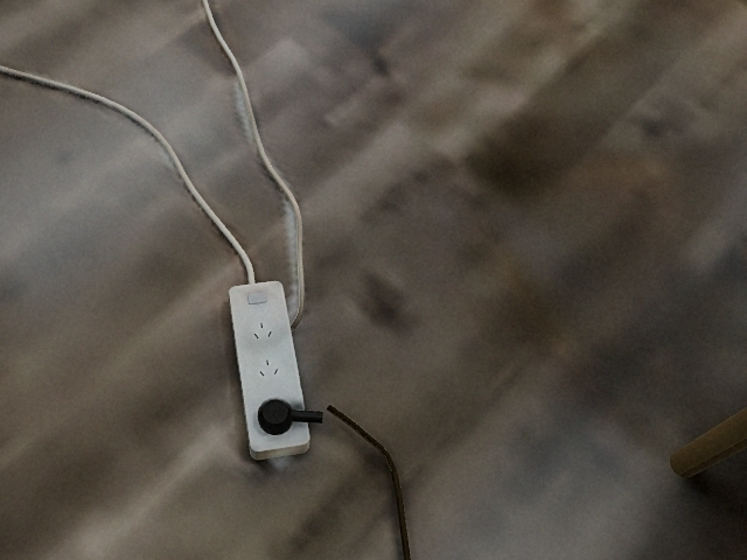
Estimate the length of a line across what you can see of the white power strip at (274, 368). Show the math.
Actual size ~ 5.9 cm
Edges: (239, 374), (297, 365)
Size in pixels = sqrt((297 - 239)**2 + (374 - 365)**2) = 59 px
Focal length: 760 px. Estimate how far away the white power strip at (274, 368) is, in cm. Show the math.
Depth = focal length * actual size / size in pixels = 760 * 5.9 / 59 = 76.0 cm
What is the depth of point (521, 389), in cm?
79.1
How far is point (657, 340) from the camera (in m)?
0.824
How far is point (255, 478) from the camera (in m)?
0.738
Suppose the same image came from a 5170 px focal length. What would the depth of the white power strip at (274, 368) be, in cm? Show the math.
Depth = focal length * actual size / size in pixels = 5170 * 5.9 / 59 = 517.0 cm
